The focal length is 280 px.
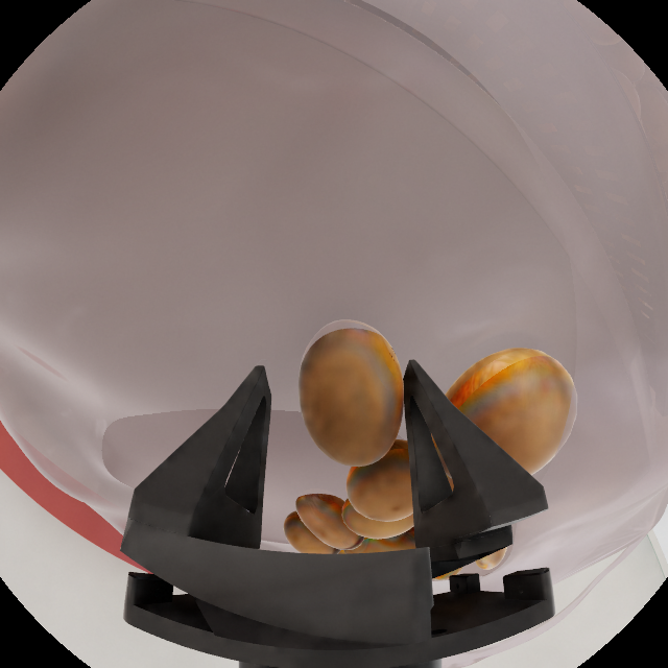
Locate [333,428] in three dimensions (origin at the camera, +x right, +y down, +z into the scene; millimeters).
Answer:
(0, 36, 105)

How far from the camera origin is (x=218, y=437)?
72mm

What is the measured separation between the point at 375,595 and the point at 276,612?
20 millimetres

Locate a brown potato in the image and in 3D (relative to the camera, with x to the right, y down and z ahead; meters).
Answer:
(330, 524), at (-0.003, 0.132, 0.167)

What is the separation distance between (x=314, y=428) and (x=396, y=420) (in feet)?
0.108

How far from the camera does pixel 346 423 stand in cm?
10.1

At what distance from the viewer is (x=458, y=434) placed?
0.237ft

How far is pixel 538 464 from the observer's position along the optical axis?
0.090 m

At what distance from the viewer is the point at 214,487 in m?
0.060

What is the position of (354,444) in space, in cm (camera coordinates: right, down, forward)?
(0.8, 4.4, 10.7)

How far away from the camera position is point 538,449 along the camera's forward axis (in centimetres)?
8.5

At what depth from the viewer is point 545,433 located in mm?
83

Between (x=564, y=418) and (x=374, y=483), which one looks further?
(x=374, y=483)

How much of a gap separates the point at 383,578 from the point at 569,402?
0.320 ft

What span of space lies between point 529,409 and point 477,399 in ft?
0.071

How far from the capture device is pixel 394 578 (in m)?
0.040

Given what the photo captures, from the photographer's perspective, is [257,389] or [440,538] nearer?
[440,538]

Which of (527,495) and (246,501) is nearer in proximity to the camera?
(527,495)
